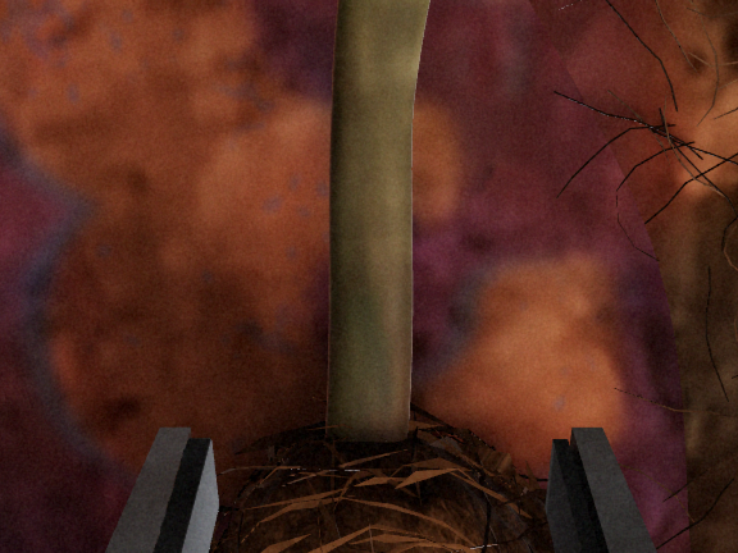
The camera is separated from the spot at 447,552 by 16cm.
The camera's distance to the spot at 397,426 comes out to 18cm.
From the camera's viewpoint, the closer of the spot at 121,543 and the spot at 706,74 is the spot at 121,543.
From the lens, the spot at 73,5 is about 21cm away.
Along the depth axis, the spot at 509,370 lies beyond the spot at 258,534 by 5cm.
